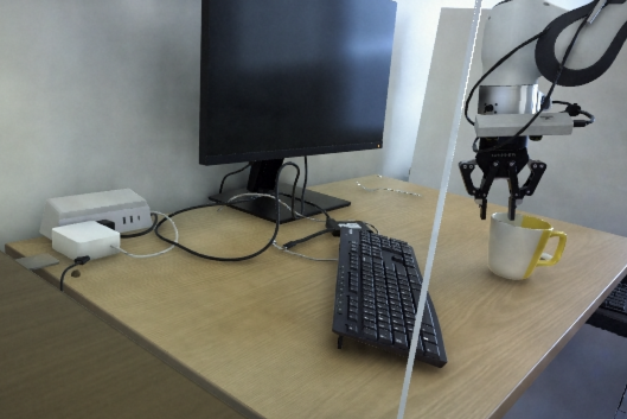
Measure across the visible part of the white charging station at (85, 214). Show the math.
Physical span ~ 19.1 cm
Endpoints: (41, 220), (149, 207)
Apparent span = sqrt((149 - 41)**2 + (220 - 207)**2) = 109 px
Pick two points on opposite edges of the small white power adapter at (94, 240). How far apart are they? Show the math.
Physical span ~ 10.6 cm
Endpoints: (52, 240), (119, 240)
Apparent span = 119 - 52 = 67 px
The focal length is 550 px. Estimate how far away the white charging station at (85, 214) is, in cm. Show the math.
Distance = focal length * physical span / apparent span = 550 * 19.1 / 109 = 96.4 cm
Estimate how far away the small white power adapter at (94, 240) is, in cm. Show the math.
Distance = focal length * physical span / apparent span = 550 * 10.6 / 67 = 87.0 cm
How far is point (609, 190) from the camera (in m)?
1.49
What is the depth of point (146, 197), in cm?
113.3
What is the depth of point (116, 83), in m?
1.01
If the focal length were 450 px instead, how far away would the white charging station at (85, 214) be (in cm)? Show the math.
Distance = focal length * physical span / apparent span = 450 * 19.1 / 109 = 78.9 cm
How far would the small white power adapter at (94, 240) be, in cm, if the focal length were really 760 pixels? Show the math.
Distance = focal length * physical span / apparent span = 760 * 10.6 / 67 = 120.2 cm
